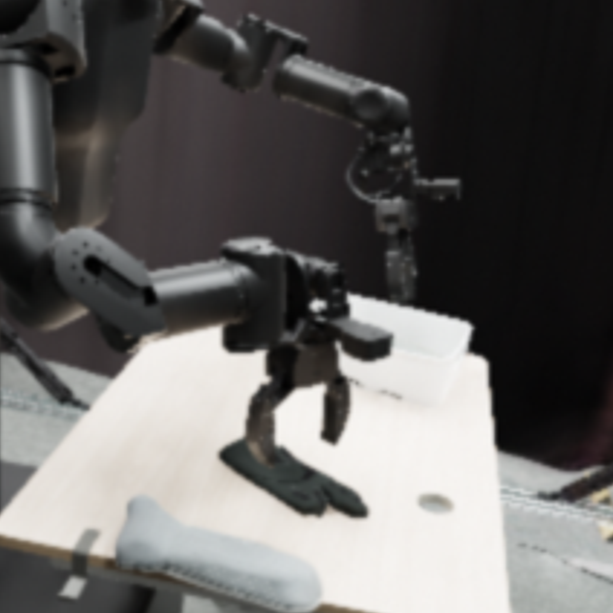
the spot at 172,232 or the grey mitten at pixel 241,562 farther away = spot at 172,232
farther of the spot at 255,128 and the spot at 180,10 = spot at 255,128
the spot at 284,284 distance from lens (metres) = 1.1
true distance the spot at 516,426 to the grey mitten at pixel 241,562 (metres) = 1.9
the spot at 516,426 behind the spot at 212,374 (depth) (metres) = 1.2
